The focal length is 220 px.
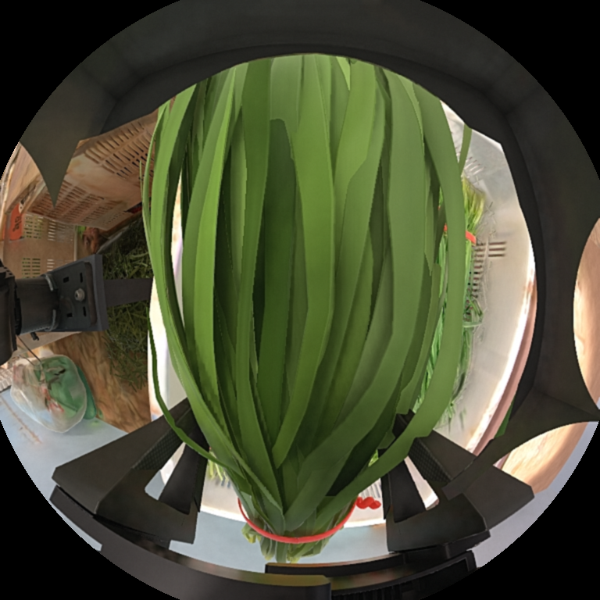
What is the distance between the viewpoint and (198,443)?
3.00 inches

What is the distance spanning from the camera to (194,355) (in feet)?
0.23

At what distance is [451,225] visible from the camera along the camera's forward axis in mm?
59

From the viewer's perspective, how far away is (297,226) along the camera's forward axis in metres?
0.06

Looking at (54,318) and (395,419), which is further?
(54,318)

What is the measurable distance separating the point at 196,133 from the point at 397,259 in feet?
0.29

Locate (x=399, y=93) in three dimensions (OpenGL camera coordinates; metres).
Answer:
(0.037, 0.077, -0.052)

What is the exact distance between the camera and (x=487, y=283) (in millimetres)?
280

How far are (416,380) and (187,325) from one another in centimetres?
8.4

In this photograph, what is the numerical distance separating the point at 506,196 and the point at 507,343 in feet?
0.81

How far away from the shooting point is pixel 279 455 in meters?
0.06

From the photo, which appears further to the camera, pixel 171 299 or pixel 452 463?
pixel 171 299

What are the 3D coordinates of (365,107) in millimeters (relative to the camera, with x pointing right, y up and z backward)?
(22, 66, -54)

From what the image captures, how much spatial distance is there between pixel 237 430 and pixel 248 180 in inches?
3.24

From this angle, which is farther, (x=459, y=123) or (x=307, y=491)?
(x=459, y=123)

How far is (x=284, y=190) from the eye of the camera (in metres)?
0.05

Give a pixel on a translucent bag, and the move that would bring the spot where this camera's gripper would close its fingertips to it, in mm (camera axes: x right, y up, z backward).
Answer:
[66, 387], offset (-814, -258, -328)

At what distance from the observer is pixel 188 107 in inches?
2.46
